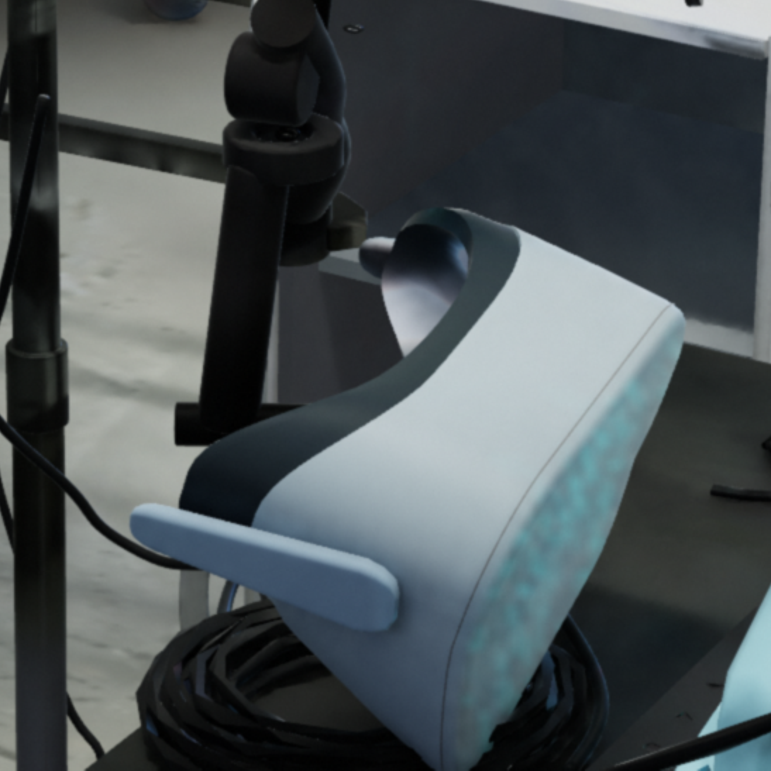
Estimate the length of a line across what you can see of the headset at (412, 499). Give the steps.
Real size ≈ 17.3 cm
Edge pixels: (302, 642), (594, 265)
Size in the image = sqrt((594 - 302)^2 + (642 - 265)^2) = 477 px
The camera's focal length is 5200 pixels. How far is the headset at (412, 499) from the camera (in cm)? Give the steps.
Depth = focal length * real size / size in the image = 5200 * 17.3 / 477 = 188.6 cm
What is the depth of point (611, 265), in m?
2.46
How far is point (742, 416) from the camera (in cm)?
208.6
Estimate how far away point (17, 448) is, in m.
2.07
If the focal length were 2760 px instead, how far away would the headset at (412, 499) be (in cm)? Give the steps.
Depth = focal length * real size / size in the image = 2760 * 17.3 / 477 = 100.1 cm
